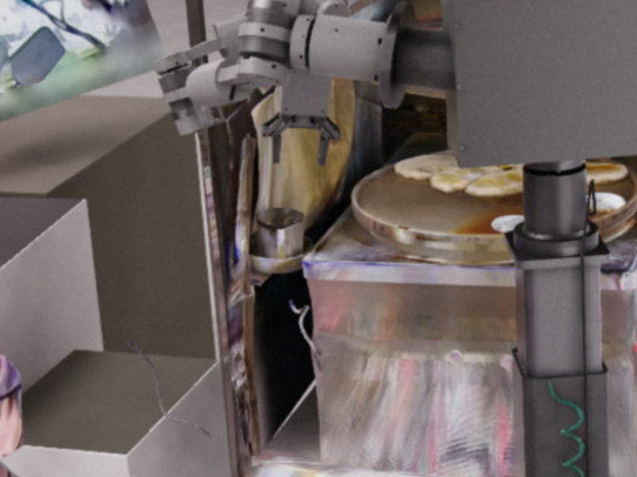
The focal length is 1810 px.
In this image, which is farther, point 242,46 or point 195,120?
point 195,120

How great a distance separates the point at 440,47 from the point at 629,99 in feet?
0.98

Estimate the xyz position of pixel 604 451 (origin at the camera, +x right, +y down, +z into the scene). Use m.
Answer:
(0.469, 0.349, 2.960)

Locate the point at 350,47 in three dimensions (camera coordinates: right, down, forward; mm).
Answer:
(50, -294, 2786)

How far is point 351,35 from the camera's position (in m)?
2.79

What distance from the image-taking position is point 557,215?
9.336 ft

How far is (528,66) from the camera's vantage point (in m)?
2.73

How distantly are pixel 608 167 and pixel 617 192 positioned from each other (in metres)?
0.09

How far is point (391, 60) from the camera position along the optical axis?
273.8 centimetres

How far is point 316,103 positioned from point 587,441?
2.812ft

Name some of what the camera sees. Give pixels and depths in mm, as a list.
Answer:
- metal cup [274,237]: 3515 mm
- oval flatbread [515,186]: 3668 mm
- metal dish [267,263]: 3526 mm

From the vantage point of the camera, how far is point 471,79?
273.5cm

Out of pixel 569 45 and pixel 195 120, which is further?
pixel 195 120

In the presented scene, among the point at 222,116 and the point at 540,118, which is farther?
the point at 222,116

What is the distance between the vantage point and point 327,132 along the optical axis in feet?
11.23

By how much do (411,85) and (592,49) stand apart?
0.927 ft

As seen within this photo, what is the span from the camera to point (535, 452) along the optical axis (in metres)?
2.95

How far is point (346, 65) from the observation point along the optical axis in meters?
2.80
